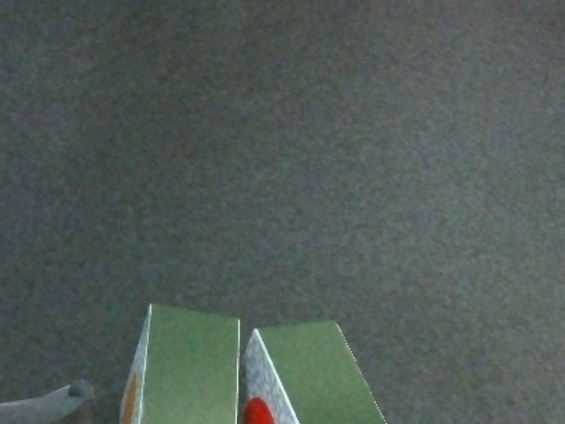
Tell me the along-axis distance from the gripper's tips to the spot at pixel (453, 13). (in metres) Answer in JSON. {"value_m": 0.414}
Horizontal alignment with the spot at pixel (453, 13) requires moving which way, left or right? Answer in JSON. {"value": "right"}
